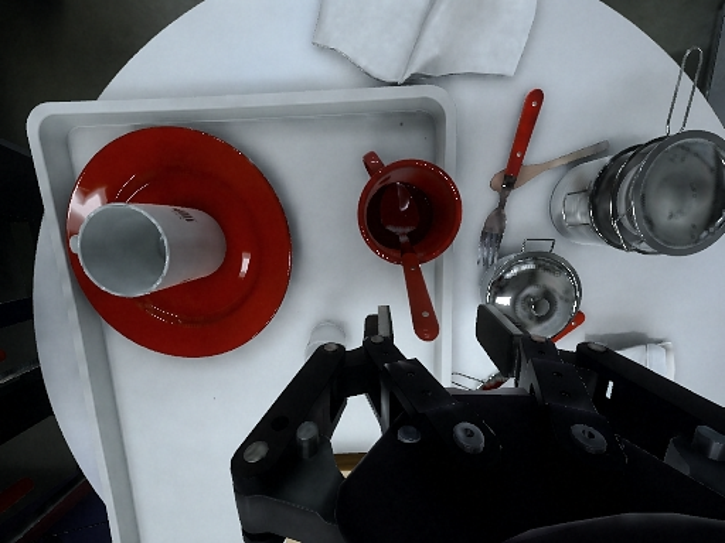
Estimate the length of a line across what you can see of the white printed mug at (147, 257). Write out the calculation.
Actual span ≈ 7.8 cm
Opposite edges: (147, 203), (147, 293)
Span in pixels = 293 − 203 = 90 px
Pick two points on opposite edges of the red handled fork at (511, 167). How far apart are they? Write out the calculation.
Actual span ≈ 18.7 cm
Opposite edges: (483, 265), (534, 89)
Span in pixels = √((534 − 483)² + (265 − 89)²) = 183 px
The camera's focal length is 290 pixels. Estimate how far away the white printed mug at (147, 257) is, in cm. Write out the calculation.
Distance from the camera = focal length × actual span ÷ span in pixels = 290 × 7.8 ÷ 90 = 25.1 cm
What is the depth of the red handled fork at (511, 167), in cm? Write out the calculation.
Distance from the camera = focal length × actual span ÷ span in pixels = 290 × 18.7 ÷ 183 = 29.6 cm
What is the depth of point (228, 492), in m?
0.40
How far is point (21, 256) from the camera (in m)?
1.06
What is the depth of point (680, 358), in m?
0.35
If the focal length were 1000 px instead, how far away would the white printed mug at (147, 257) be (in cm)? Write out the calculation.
Distance from the camera = focal length × actual span ÷ span in pixels = 1000 × 7.8 ÷ 90 = 86.7 cm
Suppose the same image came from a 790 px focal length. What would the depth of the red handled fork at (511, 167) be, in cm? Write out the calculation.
Distance from the camera = focal length × actual span ÷ span in pixels = 790 × 18.7 ÷ 183 = 80.7 cm
